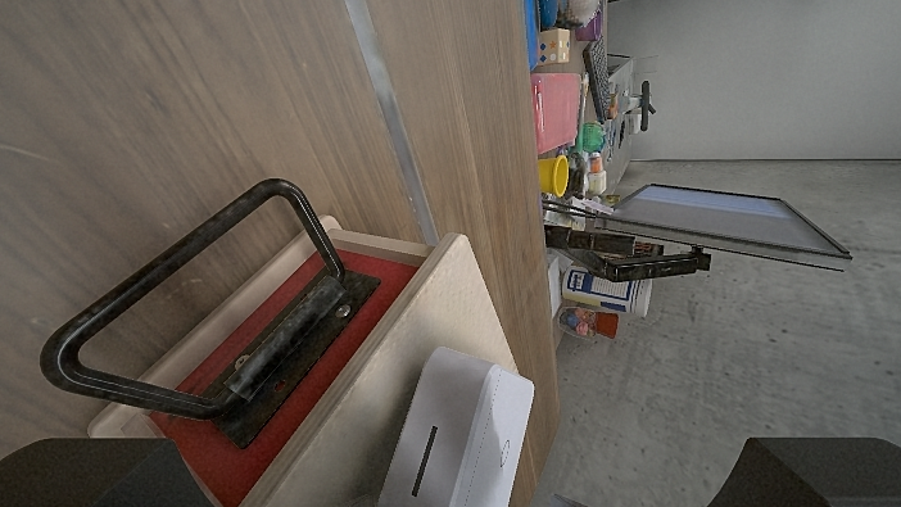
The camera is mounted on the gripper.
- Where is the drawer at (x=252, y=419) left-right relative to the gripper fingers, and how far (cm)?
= 8.3 to the left
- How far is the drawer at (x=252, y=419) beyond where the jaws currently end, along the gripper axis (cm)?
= 0.8
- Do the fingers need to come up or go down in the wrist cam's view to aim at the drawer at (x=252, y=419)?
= up
